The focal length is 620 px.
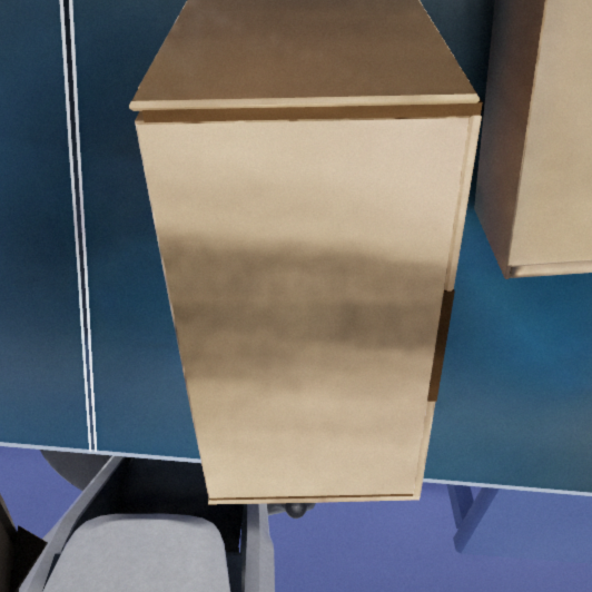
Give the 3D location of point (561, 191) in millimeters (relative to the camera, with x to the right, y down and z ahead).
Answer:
(106, -42, 247)

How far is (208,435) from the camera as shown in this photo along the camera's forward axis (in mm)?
150

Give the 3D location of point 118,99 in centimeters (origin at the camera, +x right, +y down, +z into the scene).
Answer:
(-8.2, -9.1, 28.8)

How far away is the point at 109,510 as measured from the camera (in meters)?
0.847

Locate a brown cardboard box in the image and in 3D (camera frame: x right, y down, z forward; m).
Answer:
[311, 400], at (0.003, 0.024, 0.142)

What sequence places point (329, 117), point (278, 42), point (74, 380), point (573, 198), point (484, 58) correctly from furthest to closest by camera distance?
point (74, 380) → point (484, 58) → point (573, 198) → point (278, 42) → point (329, 117)

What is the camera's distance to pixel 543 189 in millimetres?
246

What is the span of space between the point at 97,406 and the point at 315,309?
0.331m

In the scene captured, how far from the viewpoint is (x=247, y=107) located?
3.91 inches

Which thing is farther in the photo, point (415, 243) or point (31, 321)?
point (31, 321)

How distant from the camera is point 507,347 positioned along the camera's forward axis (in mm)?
385

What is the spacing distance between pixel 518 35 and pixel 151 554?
49.7 centimetres

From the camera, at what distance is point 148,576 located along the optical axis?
1.724 feet

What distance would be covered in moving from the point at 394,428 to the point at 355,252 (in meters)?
0.053

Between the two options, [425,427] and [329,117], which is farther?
[425,427]

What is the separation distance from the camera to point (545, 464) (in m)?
0.459

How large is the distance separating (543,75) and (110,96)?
0.186 metres

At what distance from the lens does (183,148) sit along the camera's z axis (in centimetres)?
10.4
